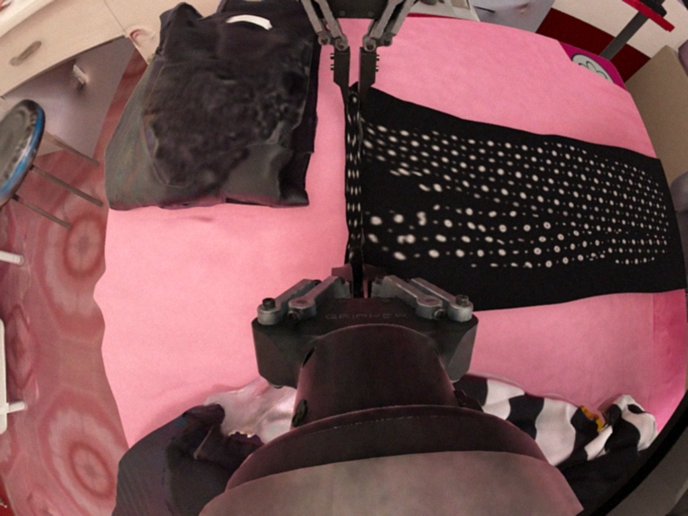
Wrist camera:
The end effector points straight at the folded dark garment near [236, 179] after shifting 0.105 meters left and 0.065 meters up.
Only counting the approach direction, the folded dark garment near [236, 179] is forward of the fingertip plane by 0.050 meters.
